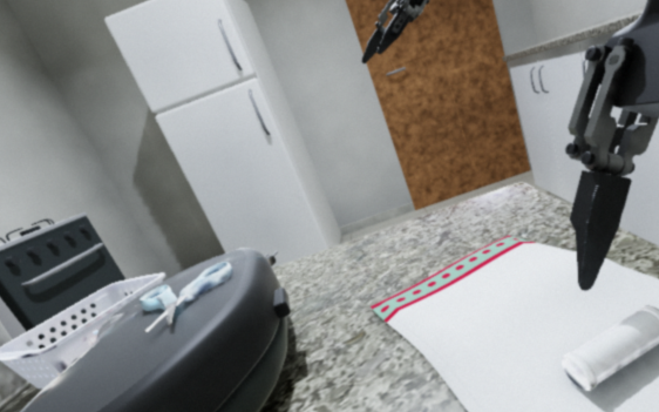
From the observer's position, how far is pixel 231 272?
33.9cm

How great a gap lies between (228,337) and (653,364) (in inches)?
8.96

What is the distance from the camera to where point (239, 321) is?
0.864ft

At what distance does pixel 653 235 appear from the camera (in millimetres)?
1280

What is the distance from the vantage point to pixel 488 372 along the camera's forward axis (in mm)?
202

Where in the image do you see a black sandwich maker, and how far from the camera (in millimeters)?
(149, 399), 208 millimeters

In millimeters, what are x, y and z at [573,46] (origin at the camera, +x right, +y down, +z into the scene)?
(940, -594, 1479)

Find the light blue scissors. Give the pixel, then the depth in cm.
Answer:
[165, 302], 31.0 cm

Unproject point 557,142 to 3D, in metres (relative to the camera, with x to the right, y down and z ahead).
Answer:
(1.121, -0.297, 1.860)

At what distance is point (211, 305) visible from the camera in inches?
11.28

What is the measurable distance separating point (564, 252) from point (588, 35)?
140.8 centimetres

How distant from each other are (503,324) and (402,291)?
0.400 ft

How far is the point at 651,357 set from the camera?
0.168m

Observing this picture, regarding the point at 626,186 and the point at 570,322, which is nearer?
the point at 626,186

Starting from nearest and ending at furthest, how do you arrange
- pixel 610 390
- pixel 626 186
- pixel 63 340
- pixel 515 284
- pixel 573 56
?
pixel 610 390
pixel 626 186
pixel 515 284
pixel 63 340
pixel 573 56

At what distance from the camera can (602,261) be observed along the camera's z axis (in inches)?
7.48

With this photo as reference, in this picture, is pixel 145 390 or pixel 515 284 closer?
pixel 145 390

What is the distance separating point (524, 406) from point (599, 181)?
0.377 feet

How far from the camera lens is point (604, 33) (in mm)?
1236
